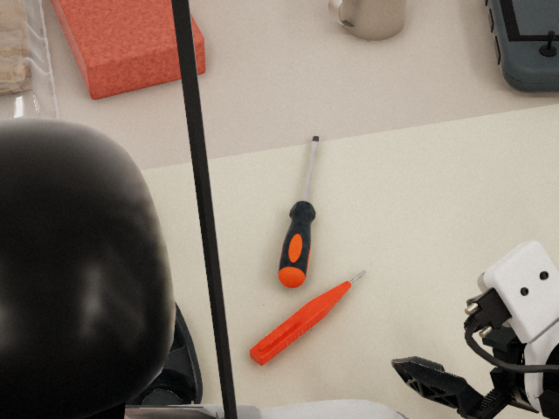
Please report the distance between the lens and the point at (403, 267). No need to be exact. The distance from the camera to the point at (403, 267) is 111 cm.
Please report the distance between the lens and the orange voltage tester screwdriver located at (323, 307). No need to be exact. The distance from the camera to the orange voltage tester screwdriver located at (323, 307) is 106 cm.
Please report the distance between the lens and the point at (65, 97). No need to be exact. The distance from the camera to the point at (65, 97) is 125 cm.
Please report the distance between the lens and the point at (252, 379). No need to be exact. The distance from the camera to the point at (252, 379) is 103 cm.
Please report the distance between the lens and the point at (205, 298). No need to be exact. The distance from the camera to the point at (205, 298) is 108 cm.
